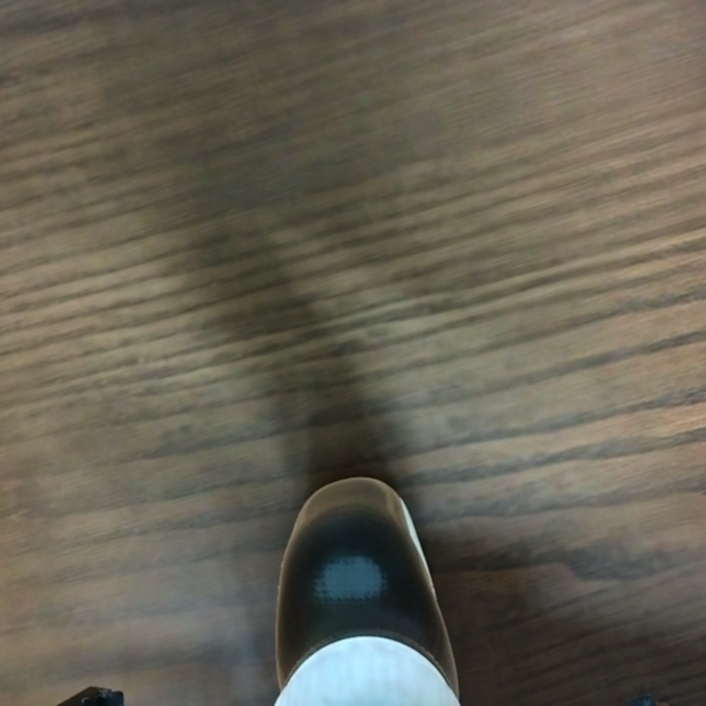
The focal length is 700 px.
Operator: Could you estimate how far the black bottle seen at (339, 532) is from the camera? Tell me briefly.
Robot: Close to 140 millimeters.
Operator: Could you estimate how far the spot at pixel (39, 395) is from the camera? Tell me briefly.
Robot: Close to 205 millimeters.
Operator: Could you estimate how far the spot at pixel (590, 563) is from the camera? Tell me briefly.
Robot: Close to 202 millimeters.
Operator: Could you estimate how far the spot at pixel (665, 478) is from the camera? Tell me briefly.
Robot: Close to 202 millimeters.
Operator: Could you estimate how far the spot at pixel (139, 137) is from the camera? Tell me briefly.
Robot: Close to 205 millimeters.
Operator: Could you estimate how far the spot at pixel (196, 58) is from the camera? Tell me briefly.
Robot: Close to 205 millimeters.
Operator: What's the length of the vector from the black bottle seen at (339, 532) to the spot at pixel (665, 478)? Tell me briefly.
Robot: Around 112 millimeters, point to point.
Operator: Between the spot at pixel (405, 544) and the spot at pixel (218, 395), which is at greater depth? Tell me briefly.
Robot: Farther: the spot at pixel (218, 395)
